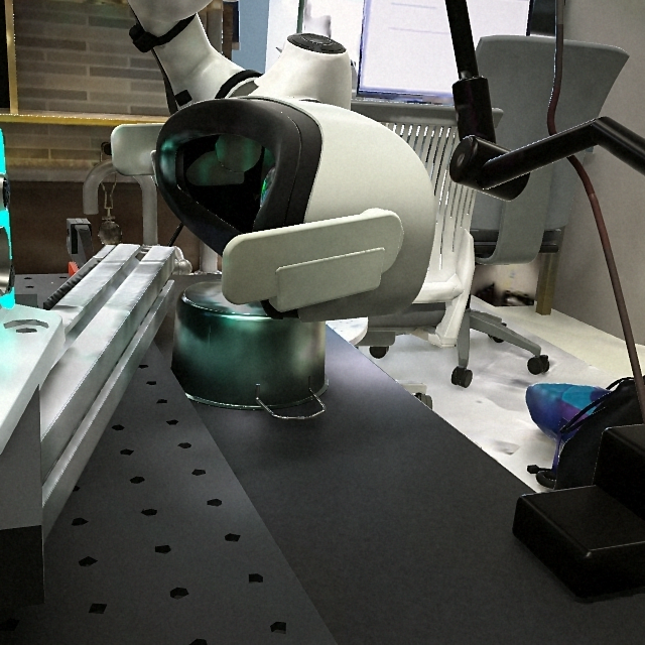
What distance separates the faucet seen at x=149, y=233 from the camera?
1.065 m.
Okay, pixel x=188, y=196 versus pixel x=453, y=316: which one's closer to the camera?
Pixel x=188, y=196.
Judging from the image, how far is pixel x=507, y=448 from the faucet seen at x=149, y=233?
1.280 m.
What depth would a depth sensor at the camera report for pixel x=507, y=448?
2.021 m.
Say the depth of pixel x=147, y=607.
0.239 m.
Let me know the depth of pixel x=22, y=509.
0.190 m.
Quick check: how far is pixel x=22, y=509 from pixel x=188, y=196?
0.311 m.
